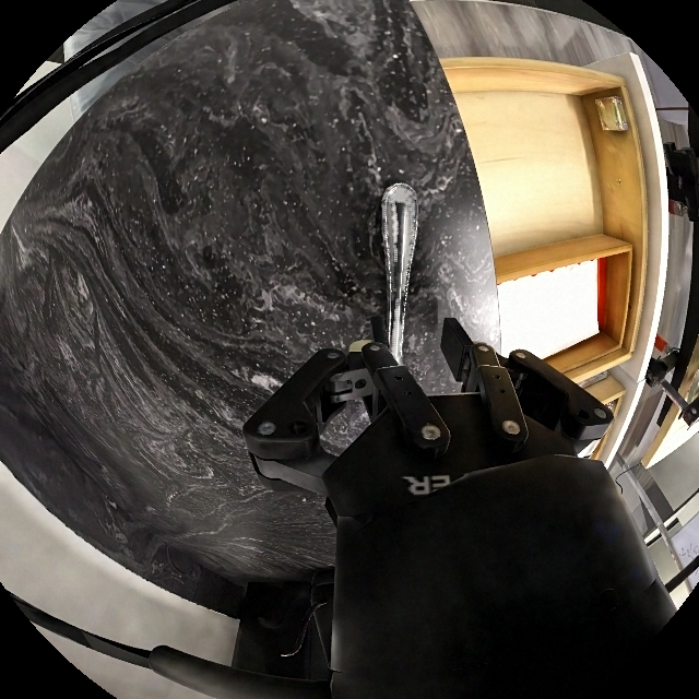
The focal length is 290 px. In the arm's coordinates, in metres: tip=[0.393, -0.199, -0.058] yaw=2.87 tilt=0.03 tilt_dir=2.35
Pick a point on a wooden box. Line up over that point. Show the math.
Wooden box: at (594, 250)
Spot straight below the gripper: (409, 324)
Gap right in the image ≈ 0.245 m
Gap up in the image ≈ 0.057 m
Image right, in the arm's axes = (cos(yaw), sin(yaw)) = (cos(2.87), sin(2.87)) = (-0.963, 0.268)
Image up, in the arm's axes = (-sin(yaw), cos(yaw)) = (-0.268, -0.963)
Move = gap right × image right + gap up × image up = 0.245 × (-0.963, 0.268) + 0.057 × (-0.268, -0.963) = (-0.251, 0.011) m
Target = tip + move = (0.393, -0.199) + (-0.251, 0.011) = (0.142, -0.188) m
Length of the move = √((-0.251)² + 0.011²) = 0.251 m
Lined up to begin with (within 0.02 m)? 0.251 ≥ 0.02, so no
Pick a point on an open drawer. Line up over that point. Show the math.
Open drawer: at (595, 174)
Spot straight below the gripper: (409, 324)
Gap right in the image ≈ 0.289 m
Gap up in the image ≈ 0.160 m
Image right, in the arm's axes = (cos(yaw), sin(yaw)) = (cos(2.87), sin(2.87)) = (-0.963, 0.268)
Image up, in the arm's axes = (-sin(yaw), cos(yaw)) = (-0.268, -0.963)
Move = gap right × image right + gap up × image up = 0.289 × (-0.963, 0.268) + 0.160 × (-0.268, -0.963) = (-0.321, -0.077) m
Target = tip + move = (0.393, -0.199) + (-0.321, -0.077) = (0.072, -0.276) m
Length of the move = √((-0.321)² + (-0.077)²) = 0.330 m
Lined up to begin with (within 0.02 m)? 0.330 ≥ 0.02, so no
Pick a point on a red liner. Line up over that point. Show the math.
Red liner: at (601, 269)
Spot straight below the gripper: (409, 324)
Gap right in the image ≈ 0.313 m
Gap up in the image ≈ 0.030 m
Image right, in the arm's axes = (cos(yaw), sin(yaw)) = (cos(2.87), sin(2.87)) = (-0.963, 0.268)
Image up, in the arm's axes = (-sin(yaw), cos(yaw)) = (-0.268, -0.963)
Move = gap right × image right + gap up × image up = 0.313 × (-0.963, 0.268) + 0.030 × (-0.268, -0.963) = (-0.309, 0.055) m
Target = tip + move = (0.393, -0.199) + (-0.309, 0.055) = (0.084, -0.144) m
Length of the move = √((-0.309)² + 0.055²) = 0.314 m
Lined up to begin with (within 0.02 m)? 0.314 ≥ 0.02, so no
